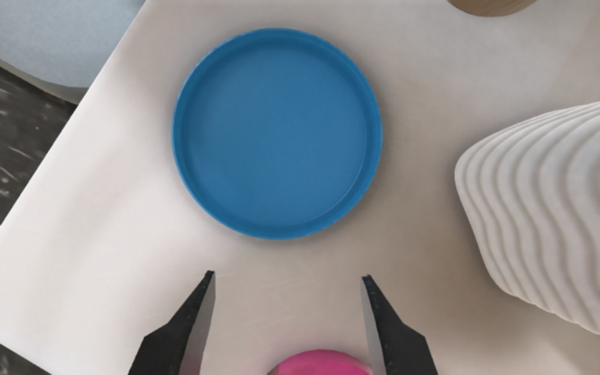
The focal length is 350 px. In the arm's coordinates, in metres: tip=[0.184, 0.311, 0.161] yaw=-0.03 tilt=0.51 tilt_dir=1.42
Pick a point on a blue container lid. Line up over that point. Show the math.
Blue container lid: at (283, 118)
Where the gripper would land: (283, 234)
Gap right in the image: about 0.000 m
Gap up in the image: about 0.079 m
Image right, in the arm's axes = (cos(yaw), sin(yaw)) = (cos(-0.03), sin(-0.03)) = (1.000, -0.030)
Image up, in the arm's axes = (-sin(yaw), cos(yaw)) = (0.030, 1.000)
Move = gap right * image right + gap up * image up = 0.000 * (1.000, -0.030) + 0.079 * (0.030, 1.000) = (0.002, 0.079) m
Goal = tip + move = (0.184, 0.311) + (0.002, 0.079) = (0.186, 0.390) m
Distance to move = sqrt(0.002^2 + 0.079^2) = 0.079 m
Lined up before moving (within 0.02 m)? 0.079 >= 0.02, so no
